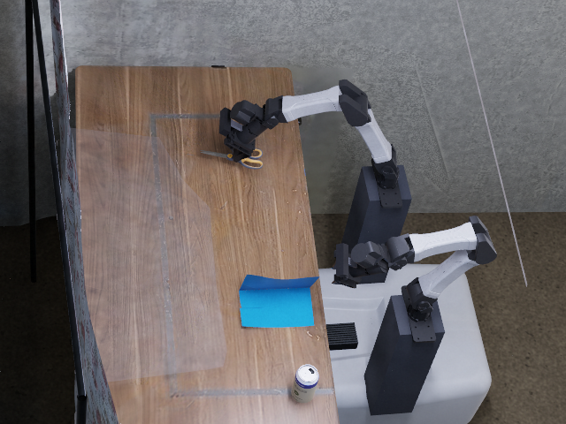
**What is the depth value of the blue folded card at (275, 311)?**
Approximately 3.97 m.

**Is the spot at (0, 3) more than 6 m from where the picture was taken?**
no

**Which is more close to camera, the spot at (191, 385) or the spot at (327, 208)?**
The spot at (191, 385), it seems.

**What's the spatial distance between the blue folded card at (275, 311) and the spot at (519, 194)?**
~1.70 m

